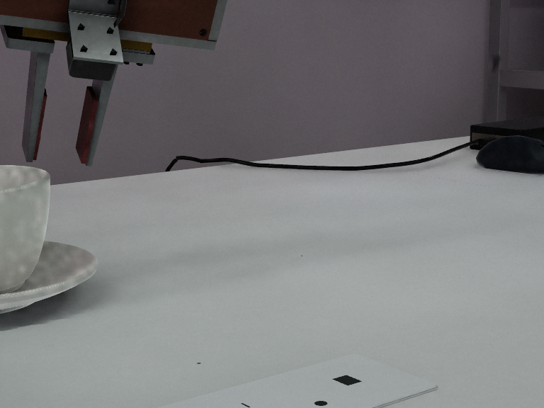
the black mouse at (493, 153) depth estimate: 44.0 in
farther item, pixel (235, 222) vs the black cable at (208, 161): the black cable at (208, 161)
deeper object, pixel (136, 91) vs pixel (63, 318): pixel (136, 91)
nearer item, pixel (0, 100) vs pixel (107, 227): pixel (107, 227)
